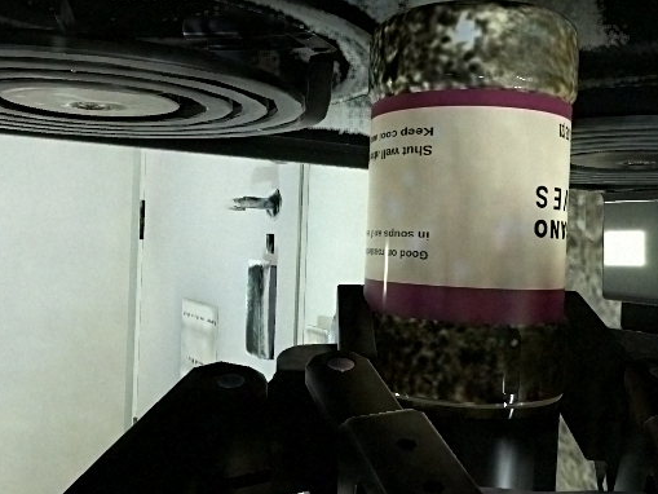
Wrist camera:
Question: Using depth, how far is the spice jar at 451,245 from pixel 581,461? Reply in plain English.
Answer: I'd say 0.612 meters.

Question: Which one is more in the foreground, pixel 348,38 or the spice jar at 451,245? Reply in plain English.
Answer: The spice jar at 451,245 is in front.

Question: Camera-to-pixel 581,461 range? Reply in plain English.
Answer: Close to 0.673 meters.

Question: Could you work out the distance between pixel 581,197 and pixel 614,448? Reply in plain English.
Answer: I get 0.593 meters.

Question: the depth at pixel 614,448? Reply in plain English.
Answer: Its depth is about 0.128 meters.

Question: quick check: pixel 207,151 or pixel 212,299 closer to cam? Reply in plain English.
Answer: Pixel 207,151 is closer.

Question: What's the camera's distance to pixel 581,197? Reply in plain English.
Answer: It's roughly 0.682 meters from the lens.

Question: Quick one: depth of pixel 623,366? Reply in plain English.
Answer: That's 0.131 meters.

